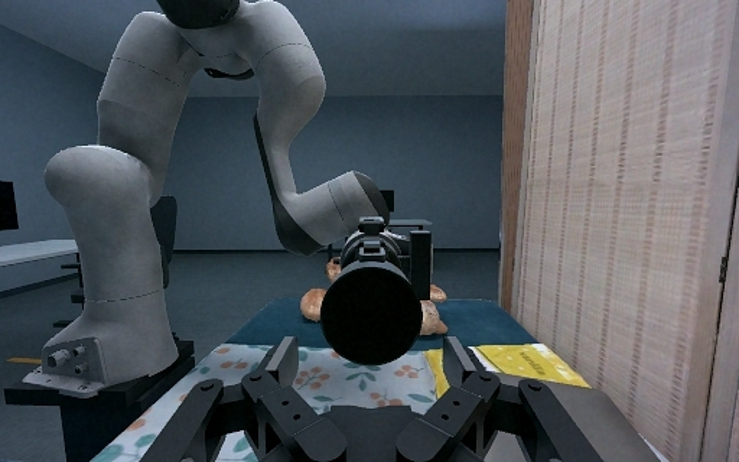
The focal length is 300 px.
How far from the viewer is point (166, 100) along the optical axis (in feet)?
1.667

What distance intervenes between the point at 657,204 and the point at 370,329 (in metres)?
0.553

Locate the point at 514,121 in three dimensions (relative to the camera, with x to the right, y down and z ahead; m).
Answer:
(0.438, -0.329, 0.903)

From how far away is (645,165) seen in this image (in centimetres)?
52.4

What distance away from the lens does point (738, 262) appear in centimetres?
40.2

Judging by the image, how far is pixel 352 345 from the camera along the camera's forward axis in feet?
0.820

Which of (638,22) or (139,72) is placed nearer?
(139,72)

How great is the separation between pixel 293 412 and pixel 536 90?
38.10 inches

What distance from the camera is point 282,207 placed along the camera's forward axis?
1.548ft

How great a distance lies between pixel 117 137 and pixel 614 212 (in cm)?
92.7

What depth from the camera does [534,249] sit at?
824 millimetres

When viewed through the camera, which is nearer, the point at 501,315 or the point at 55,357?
the point at 55,357

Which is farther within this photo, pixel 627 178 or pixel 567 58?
pixel 567 58

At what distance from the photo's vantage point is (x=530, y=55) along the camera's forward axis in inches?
32.90

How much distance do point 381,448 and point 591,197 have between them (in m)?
0.731

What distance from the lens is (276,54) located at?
46.4 centimetres

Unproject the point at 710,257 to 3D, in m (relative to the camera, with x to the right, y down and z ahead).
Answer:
(0.492, 0.038, 0.432)

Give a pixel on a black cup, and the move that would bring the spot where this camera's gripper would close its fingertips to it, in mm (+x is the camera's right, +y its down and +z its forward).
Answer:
(365, 308), offset (-4, 5, 112)
